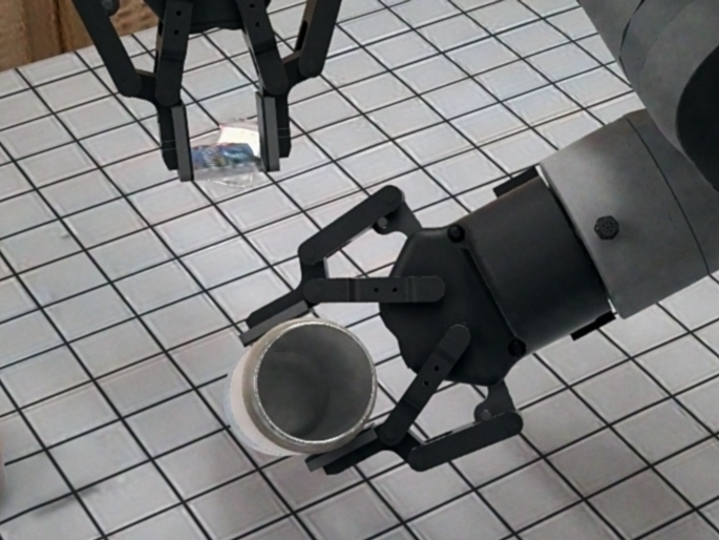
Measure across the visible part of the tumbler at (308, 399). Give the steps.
True size ≈ 6.3 cm
Edges: (257, 340), (346, 443)
Size in pixels = √((346 − 257)² + (443 − 340)²) = 136 px
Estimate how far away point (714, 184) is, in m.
0.755
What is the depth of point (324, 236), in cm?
82.5
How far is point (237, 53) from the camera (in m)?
1.277
